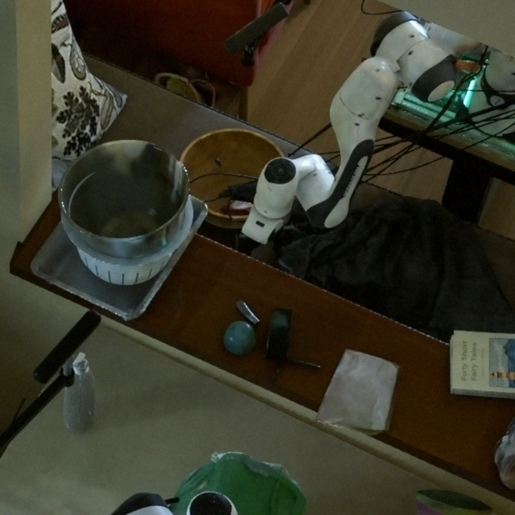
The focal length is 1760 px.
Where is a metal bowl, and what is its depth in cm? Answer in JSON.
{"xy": [151, 191], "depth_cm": 355.6}
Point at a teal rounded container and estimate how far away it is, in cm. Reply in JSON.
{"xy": [234, 342], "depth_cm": 347.3}
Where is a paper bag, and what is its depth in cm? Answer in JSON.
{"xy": [348, 392], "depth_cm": 345.9}
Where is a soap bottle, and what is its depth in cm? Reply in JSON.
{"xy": [73, 414], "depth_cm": 347.7}
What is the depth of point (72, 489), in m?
3.475
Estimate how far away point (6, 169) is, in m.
3.412
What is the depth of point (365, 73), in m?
3.766
